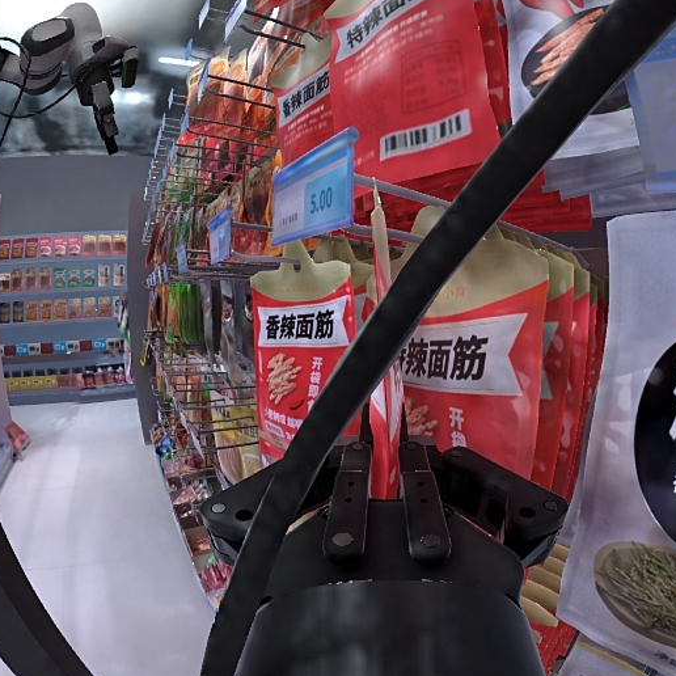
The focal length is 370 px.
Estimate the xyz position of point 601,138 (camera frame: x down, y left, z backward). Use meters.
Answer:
(-0.109, -0.143, -0.144)

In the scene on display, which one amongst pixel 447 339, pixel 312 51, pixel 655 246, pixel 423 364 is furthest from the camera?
pixel 312 51

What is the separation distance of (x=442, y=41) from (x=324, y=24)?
1.302 feet

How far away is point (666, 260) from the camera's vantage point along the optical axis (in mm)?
118

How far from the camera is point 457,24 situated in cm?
17.9

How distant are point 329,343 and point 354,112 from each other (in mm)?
216

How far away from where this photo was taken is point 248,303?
37.70 inches

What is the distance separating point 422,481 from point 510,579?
0.156 feet

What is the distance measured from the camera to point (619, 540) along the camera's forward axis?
0.451 feet

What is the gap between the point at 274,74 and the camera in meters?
0.603

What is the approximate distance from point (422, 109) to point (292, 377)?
277mm

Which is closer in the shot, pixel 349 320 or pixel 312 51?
pixel 349 320

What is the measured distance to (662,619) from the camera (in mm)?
100

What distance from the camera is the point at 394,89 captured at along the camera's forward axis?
0.231m

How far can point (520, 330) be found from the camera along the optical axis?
6.62 inches

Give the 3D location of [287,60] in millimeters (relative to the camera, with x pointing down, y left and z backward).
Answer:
(-517, 111, -557)

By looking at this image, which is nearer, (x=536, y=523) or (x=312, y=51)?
(x=536, y=523)

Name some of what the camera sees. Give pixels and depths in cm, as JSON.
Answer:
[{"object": "large red packet", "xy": [414, 114], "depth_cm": 22.5}]
